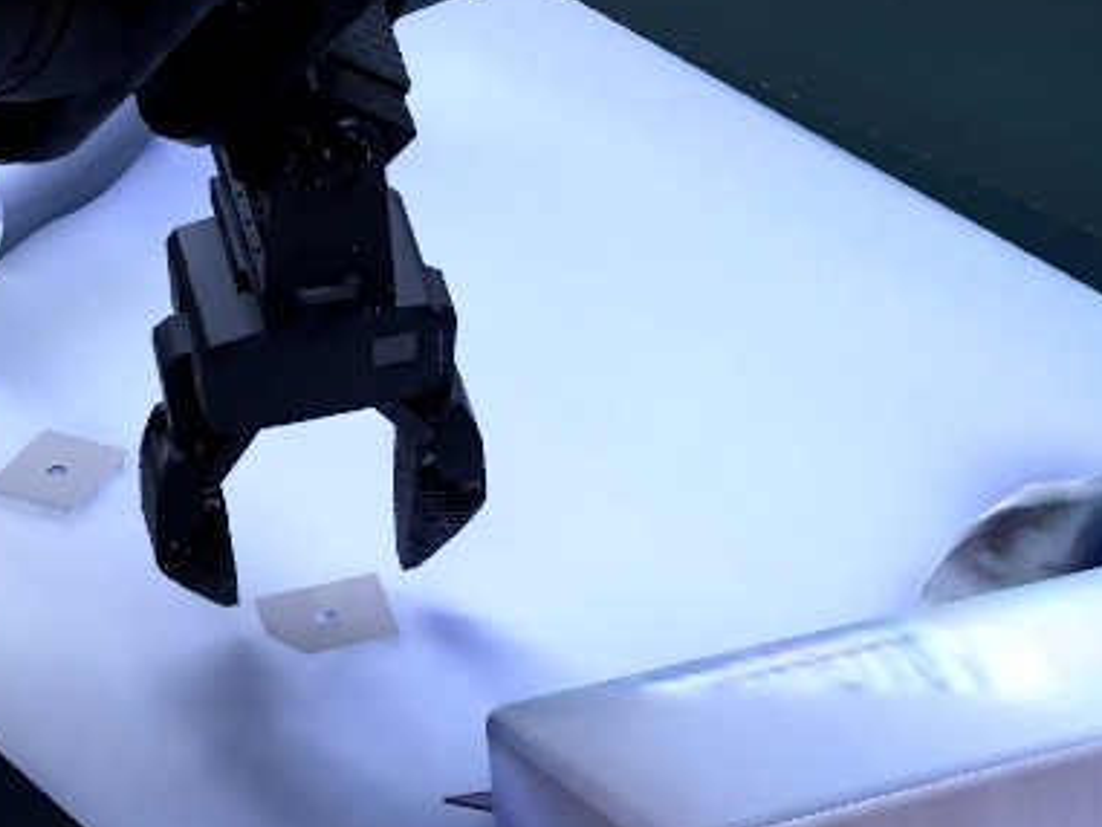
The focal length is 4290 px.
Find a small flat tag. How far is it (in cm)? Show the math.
Pixel: (360, 605)
Endpoints: (265, 630), (387, 604)
Apparent span = sqrt((387 - 265)**2 + (630 - 604)**2) = 125 px
Real span ~ 4.4 cm
Distance from the camera = focal length * real span / apparent span = 4290 * 4.4 / 125 = 151.0 cm
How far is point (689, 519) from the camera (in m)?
1.569
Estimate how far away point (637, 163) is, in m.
1.788
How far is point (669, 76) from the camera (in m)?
1.851
